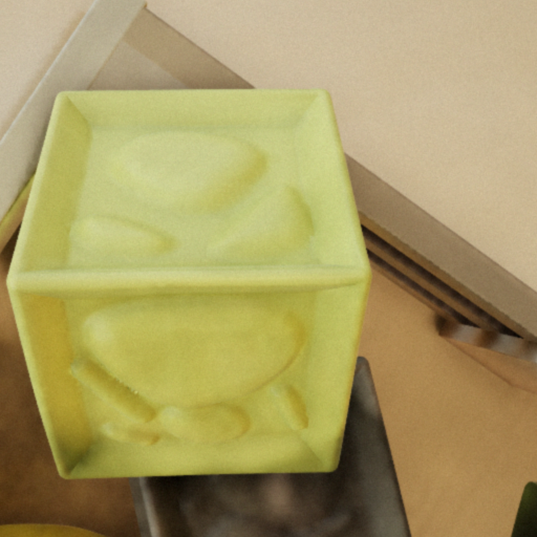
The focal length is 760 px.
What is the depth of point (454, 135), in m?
0.228
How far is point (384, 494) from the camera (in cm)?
16.4
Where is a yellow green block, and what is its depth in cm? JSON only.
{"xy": [188, 270], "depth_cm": 11.1}
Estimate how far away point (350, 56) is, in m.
0.219
